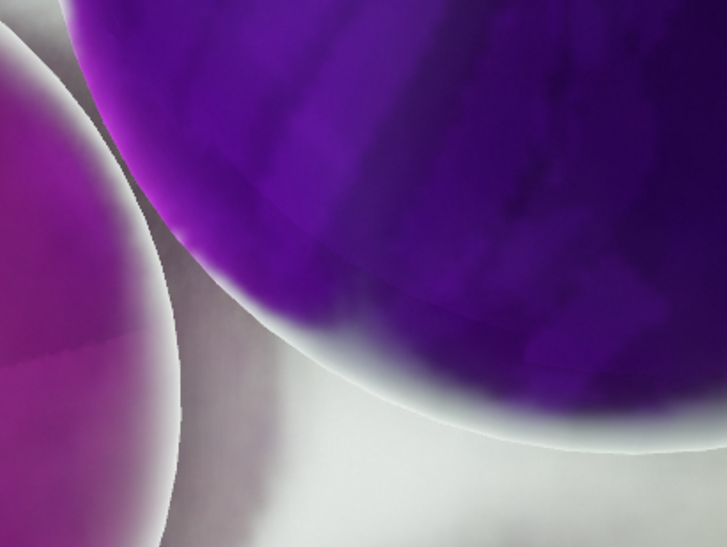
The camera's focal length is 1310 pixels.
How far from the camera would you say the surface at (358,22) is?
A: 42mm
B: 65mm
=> B: 65mm
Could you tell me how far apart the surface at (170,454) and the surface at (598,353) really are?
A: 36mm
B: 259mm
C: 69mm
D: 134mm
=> A: 36mm
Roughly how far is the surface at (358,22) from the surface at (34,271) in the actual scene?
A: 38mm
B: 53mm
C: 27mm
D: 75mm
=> C: 27mm
